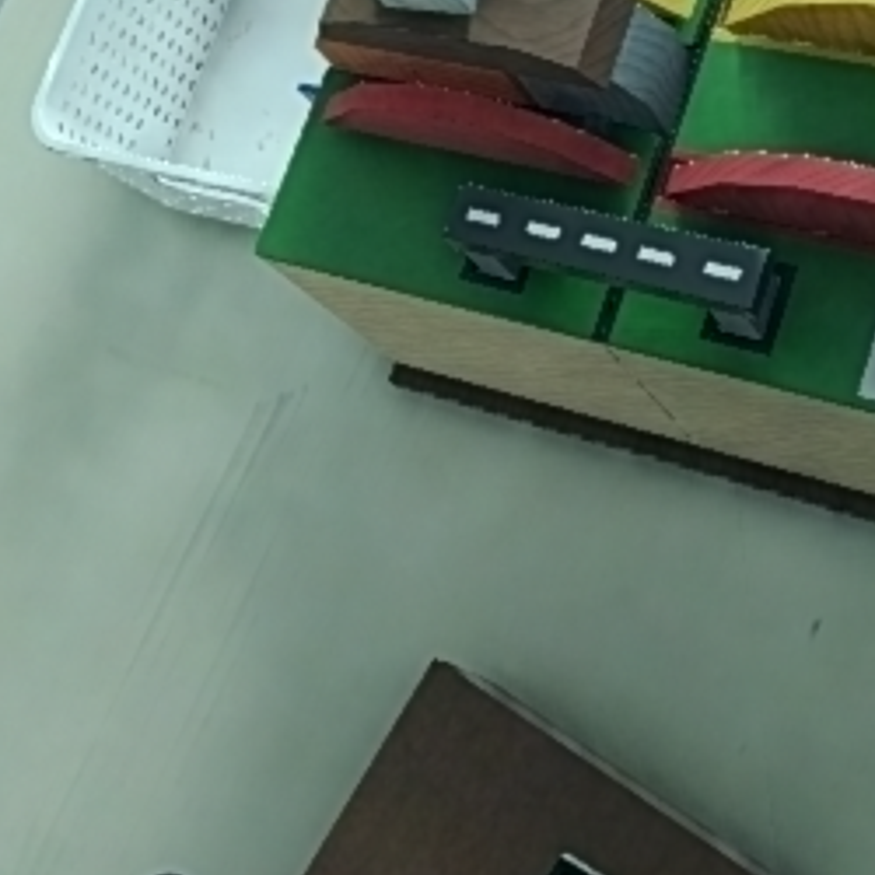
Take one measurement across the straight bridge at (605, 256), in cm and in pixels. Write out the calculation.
True size ≈ 10.0 cm
Edge pixels: (448, 218), (773, 297)
Size in the image = √((773 − 448)² + (297 − 218)²) = 334 px
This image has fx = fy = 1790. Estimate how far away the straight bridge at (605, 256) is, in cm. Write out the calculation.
Distance = focal length × true size ÷ size in the image = 1790 × 10.0 ÷ 334 = 53.6 cm
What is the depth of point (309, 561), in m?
0.689
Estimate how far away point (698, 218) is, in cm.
53.6
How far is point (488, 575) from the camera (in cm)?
65.9
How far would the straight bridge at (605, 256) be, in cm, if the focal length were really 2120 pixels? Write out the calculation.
Distance = focal length × true size ÷ size in the image = 2120 × 10.0 ÷ 334 = 63.5 cm
